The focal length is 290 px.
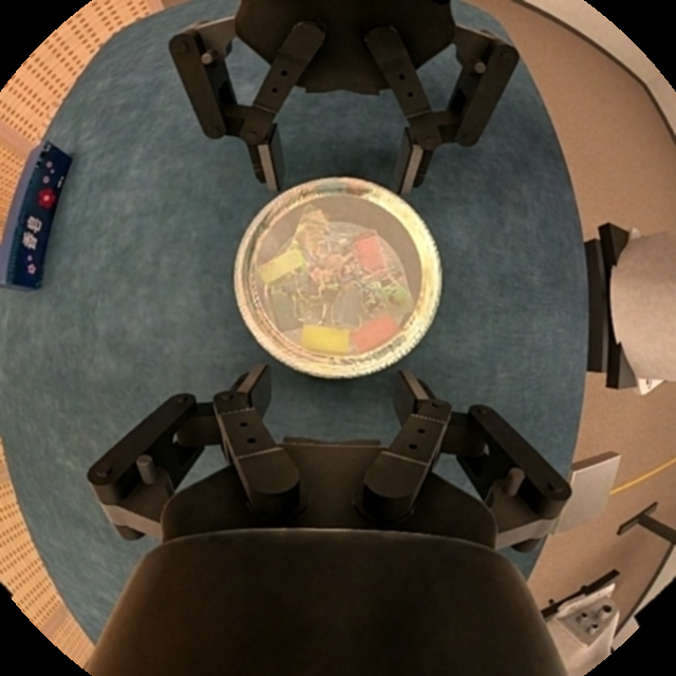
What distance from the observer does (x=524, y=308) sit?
0.647 ft

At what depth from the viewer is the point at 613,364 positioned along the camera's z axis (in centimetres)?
19.3

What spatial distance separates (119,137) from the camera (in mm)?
190

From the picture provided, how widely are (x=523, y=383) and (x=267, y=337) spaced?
0.642 feet

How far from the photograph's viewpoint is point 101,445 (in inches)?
7.33

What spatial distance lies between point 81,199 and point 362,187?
0.288m

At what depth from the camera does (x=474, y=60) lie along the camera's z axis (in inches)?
2.64

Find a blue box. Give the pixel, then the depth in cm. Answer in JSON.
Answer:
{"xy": [27, 274], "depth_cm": 16.3}

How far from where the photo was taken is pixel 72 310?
0.614 feet

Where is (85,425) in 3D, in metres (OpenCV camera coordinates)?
(-0.235, 0.081, 0.186)

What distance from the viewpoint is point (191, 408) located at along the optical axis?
98 millimetres

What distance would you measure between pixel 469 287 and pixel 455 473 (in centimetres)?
14.3

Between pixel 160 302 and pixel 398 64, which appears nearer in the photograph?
pixel 398 64

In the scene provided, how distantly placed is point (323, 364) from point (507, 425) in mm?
87

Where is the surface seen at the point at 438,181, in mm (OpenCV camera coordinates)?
(80, -125, 197)

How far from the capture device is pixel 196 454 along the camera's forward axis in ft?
0.329

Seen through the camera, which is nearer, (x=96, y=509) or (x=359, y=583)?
(x=359, y=583)

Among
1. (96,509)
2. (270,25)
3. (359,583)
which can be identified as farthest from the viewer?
(96,509)
